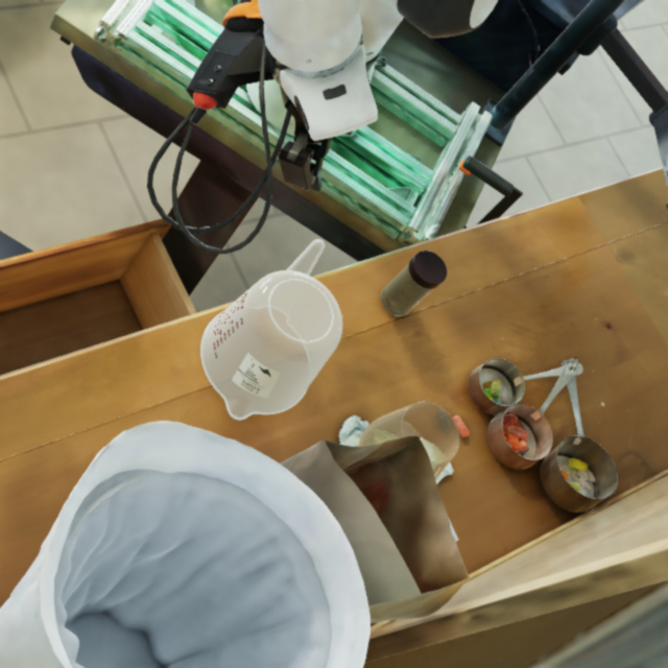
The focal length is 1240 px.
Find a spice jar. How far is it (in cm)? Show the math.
Location: (402, 295)
Edges: (391, 280), (416, 305)
Apparent size = √((416 − 391)² + (305 − 280)²) = 35 px
True size ≈ 4.1 cm
Depth = focal length × true size ÷ apparent size = 1240 × 4.1 ÷ 35 = 145.3 cm
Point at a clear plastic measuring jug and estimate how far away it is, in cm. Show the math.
Location: (245, 339)
Edges: (214, 388), (336, 299)
Apparent size = √((336 − 214)² + (388 − 299)²) = 151 px
True size ≈ 16.3 cm
Depth = focal length × true size ÷ apparent size = 1240 × 16.3 ÷ 151 = 133.9 cm
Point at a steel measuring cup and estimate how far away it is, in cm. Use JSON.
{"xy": [540, 430], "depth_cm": 148.5}
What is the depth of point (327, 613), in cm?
95.4
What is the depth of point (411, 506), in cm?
110.7
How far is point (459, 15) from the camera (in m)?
1.03
